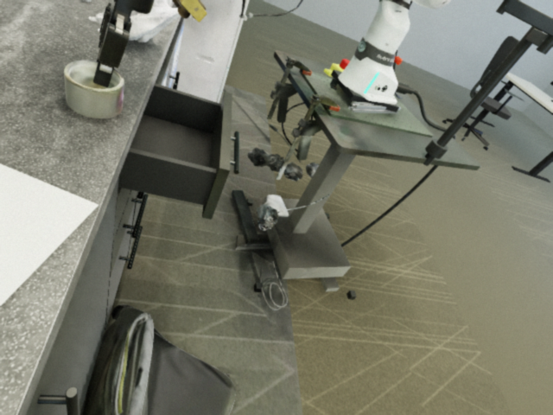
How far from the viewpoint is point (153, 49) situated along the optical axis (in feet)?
2.41

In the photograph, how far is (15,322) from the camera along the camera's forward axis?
287 mm

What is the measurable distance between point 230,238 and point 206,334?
1.585 ft

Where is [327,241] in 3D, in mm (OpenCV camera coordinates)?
(252, 170, 1648)

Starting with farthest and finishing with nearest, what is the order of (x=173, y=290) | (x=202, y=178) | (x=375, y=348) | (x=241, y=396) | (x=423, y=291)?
(x=423, y=291) > (x=375, y=348) > (x=173, y=290) > (x=241, y=396) > (x=202, y=178)

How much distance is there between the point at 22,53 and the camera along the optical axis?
54.8 cm

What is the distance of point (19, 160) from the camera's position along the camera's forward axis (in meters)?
0.40

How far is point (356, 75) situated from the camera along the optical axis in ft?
3.48

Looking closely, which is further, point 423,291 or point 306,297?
point 423,291

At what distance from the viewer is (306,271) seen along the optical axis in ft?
4.91

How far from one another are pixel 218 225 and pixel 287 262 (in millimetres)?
397

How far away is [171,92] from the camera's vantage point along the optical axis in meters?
0.78

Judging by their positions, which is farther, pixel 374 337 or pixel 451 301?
pixel 451 301

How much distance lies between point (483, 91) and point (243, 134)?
5.212 ft

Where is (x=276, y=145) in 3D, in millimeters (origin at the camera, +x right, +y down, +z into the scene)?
(-3, -433, 2319)

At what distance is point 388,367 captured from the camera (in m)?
1.42

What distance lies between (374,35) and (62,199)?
37.67 inches
